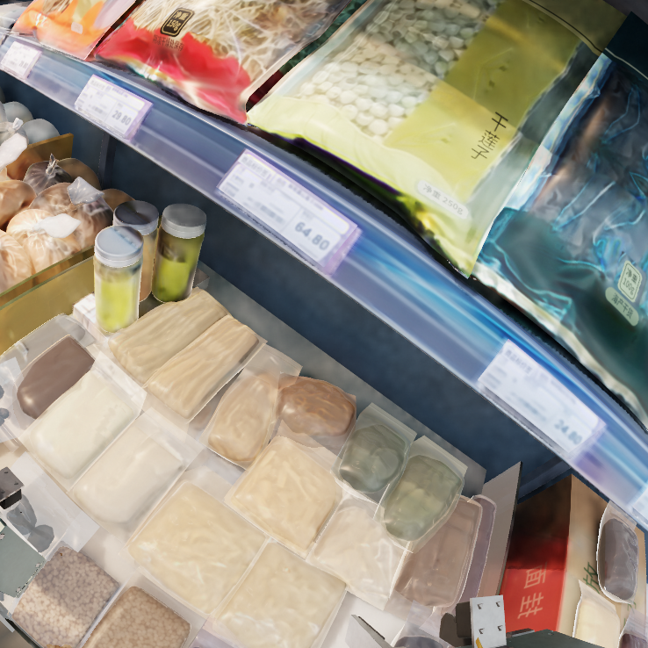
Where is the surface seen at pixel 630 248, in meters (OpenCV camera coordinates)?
(0.203, -0.055, 0.203)

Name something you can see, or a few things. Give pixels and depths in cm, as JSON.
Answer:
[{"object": "ridged beige bag", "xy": [135, 344], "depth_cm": 46.6}, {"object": "tan food pack", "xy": [308, 495], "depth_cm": 41.6}]

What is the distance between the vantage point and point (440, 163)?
0.231 metres

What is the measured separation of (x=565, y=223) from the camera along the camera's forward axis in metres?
0.219

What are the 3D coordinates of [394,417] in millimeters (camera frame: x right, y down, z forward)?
(113, 150, 611)

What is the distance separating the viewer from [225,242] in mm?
636

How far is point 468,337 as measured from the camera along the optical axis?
0.760 feet

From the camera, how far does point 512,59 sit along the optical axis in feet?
0.708

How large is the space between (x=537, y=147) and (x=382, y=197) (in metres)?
0.119

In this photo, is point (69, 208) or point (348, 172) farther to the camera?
point (69, 208)

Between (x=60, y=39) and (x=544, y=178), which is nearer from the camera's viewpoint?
(x=544, y=178)

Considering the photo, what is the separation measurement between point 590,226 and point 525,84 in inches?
4.44

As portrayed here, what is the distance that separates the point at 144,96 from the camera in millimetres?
264

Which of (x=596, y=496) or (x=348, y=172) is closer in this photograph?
(x=348, y=172)

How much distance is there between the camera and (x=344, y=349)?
62.8 centimetres

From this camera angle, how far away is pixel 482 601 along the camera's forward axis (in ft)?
0.579

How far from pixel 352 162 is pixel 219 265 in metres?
0.472

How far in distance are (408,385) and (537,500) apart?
0.945 feet
